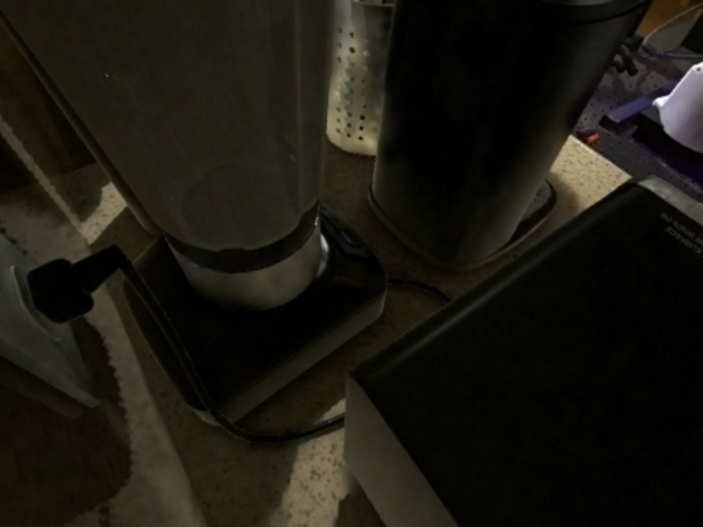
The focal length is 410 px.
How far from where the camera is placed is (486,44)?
9.95 inches

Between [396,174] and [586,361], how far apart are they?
0.276 metres

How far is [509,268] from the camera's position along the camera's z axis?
17.7 cm

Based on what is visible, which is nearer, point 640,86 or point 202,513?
point 202,513

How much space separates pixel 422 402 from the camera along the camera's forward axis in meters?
0.141

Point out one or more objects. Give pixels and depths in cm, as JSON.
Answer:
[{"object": "black coffee machine", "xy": [445, 137], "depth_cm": 31.9}]

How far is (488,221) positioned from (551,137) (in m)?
0.089

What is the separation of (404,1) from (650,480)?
0.303 metres

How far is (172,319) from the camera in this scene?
0.301 metres

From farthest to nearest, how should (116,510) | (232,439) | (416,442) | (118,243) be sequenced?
(118,243)
(232,439)
(116,510)
(416,442)

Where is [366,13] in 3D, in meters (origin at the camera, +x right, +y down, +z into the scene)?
(0.014, -0.233, 0.385)

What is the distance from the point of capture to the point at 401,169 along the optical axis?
1.255ft

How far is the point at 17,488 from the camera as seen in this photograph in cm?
12.1

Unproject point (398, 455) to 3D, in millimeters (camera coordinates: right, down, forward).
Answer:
(17, 68, 145)

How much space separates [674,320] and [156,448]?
299mm

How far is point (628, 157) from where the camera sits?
69.3 cm

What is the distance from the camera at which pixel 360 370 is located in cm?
15.0

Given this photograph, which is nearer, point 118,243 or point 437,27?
point 437,27
